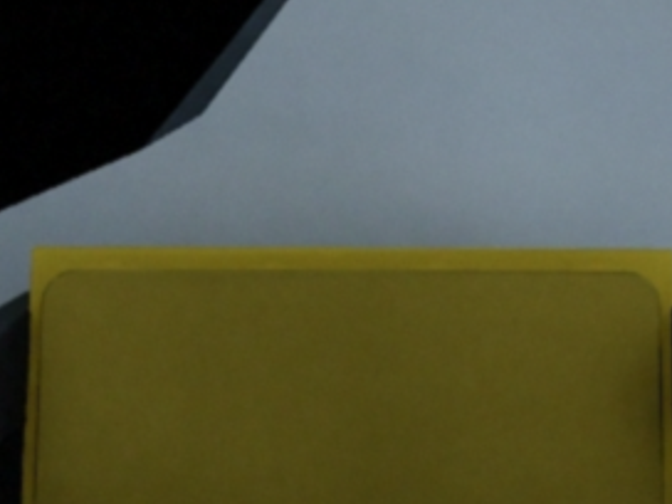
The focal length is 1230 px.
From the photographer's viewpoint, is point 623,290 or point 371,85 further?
point 371,85

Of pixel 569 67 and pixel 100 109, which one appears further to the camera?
pixel 569 67

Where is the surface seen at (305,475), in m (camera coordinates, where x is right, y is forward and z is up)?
(-0.003, 0.116, -0.021)

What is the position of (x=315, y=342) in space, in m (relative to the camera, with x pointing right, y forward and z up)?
(-0.002, 0.117, -0.008)

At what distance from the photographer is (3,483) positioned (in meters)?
0.12

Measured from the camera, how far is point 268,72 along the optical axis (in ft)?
0.57

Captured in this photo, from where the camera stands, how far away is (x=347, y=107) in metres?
0.17

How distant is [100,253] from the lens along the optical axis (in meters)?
0.12

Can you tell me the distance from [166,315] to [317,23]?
7.0cm

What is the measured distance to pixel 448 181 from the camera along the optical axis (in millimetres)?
172

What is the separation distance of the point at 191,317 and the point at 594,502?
4.1cm

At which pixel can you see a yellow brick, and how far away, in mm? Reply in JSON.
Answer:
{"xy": [189, 403], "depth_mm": 117}

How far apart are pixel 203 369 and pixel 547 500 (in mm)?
34

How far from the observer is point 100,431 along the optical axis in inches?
4.63

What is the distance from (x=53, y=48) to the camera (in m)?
0.02

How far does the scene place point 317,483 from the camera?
116 mm
